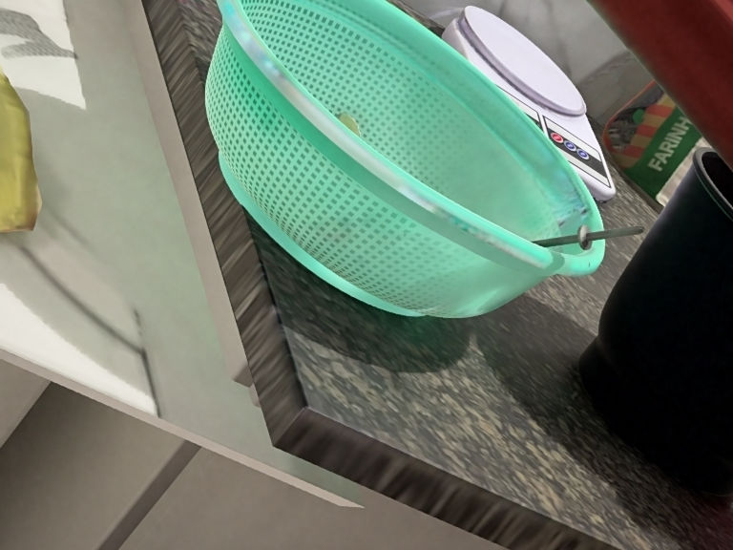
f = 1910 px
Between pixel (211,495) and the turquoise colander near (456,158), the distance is 30 cm.
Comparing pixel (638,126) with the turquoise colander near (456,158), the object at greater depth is pixel (638,126).
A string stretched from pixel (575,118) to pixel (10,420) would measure 70 cm.
